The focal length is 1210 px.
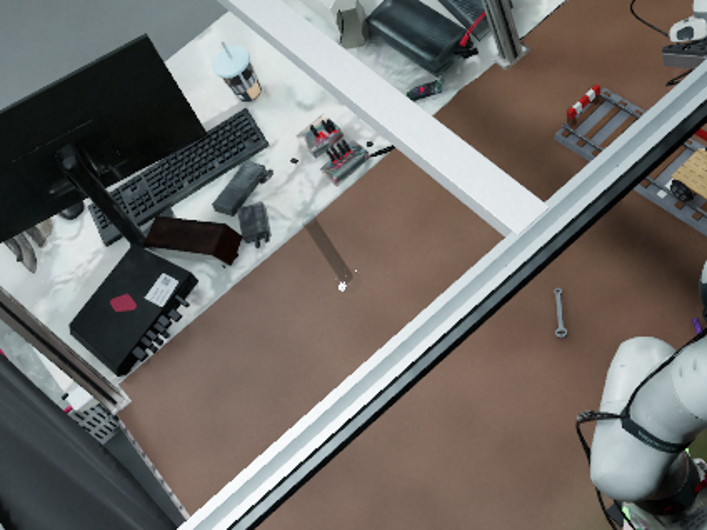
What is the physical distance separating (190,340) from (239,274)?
18.4cm

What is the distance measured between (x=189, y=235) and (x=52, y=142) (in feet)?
1.15

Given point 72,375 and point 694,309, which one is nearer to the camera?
point 694,309

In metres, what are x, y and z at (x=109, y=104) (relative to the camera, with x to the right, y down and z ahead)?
(-0.516, -0.340, 2.556)

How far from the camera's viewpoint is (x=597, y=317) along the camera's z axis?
7.536 feet

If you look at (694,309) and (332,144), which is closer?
(694,309)

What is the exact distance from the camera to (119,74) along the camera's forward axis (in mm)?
2506

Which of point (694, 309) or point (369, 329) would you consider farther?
point (369, 329)

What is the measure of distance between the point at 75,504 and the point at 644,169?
0.98 metres

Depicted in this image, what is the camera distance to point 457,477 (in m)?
2.22

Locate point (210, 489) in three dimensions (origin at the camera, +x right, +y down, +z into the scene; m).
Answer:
(-0.280, 0.440, 2.377)

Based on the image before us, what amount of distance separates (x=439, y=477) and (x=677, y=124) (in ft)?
4.41

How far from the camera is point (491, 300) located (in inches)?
38.57

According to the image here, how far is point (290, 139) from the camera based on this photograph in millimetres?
2816

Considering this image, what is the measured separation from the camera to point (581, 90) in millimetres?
2600

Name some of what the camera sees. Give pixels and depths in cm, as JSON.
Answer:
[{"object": "screen", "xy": [27, 140], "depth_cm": 255.6}, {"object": "dark brown box", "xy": [219, 244], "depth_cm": 257.7}]

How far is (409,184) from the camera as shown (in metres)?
2.62

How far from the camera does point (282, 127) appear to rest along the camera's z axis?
2.85 m
